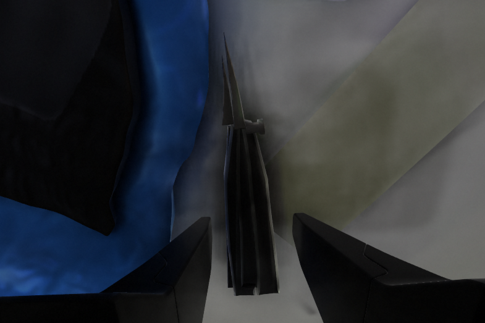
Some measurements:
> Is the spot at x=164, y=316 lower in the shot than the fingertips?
yes
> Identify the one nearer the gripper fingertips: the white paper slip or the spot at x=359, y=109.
spot at x=359, y=109
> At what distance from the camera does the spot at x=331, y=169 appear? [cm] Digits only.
12.2
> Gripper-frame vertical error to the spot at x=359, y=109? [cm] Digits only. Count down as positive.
-4.6
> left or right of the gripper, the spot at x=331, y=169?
right
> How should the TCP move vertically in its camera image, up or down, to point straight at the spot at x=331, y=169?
up
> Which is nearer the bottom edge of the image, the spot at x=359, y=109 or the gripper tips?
the gripper tips
